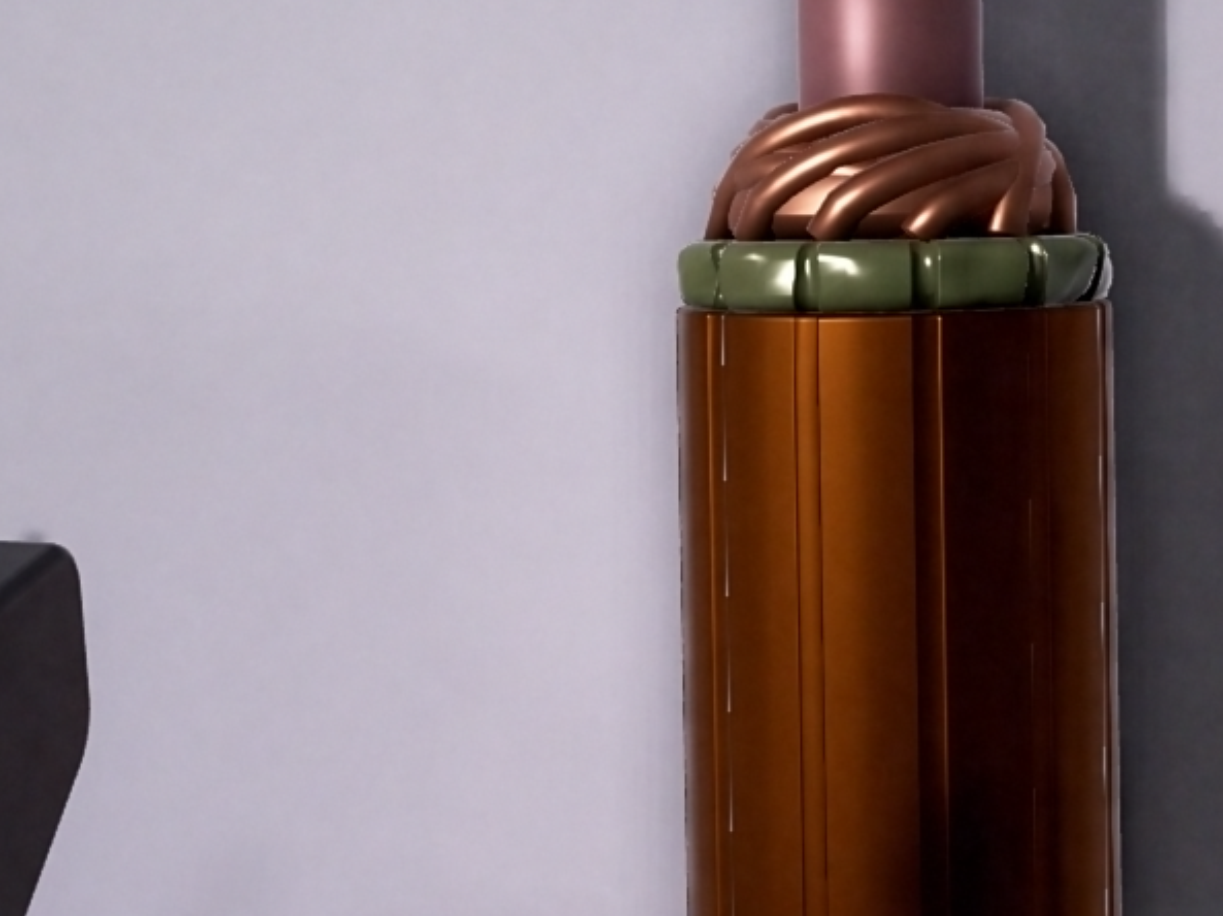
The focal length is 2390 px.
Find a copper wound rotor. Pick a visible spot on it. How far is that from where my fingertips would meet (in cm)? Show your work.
Where the fingertips would meet: at (1027, 696), depth ≈ 11.1 cm
Copper wound rotor: at (823, 615), depth ≈ 16.2 cm
Forward = object depth - fingertip depth = 16.2 - 11.1 = 5.1 cm
Right of the fingertips ≈ -1.2 cm
Down from the fingertips ≈ 0.4 cm
Straight-line distance = √(forward² + right² + down²) = √(5.1² + (-1.2)² + 0.4²) = 5.3 cm
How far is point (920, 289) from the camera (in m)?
0.162
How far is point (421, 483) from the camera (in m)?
0.193
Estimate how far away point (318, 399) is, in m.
0.192
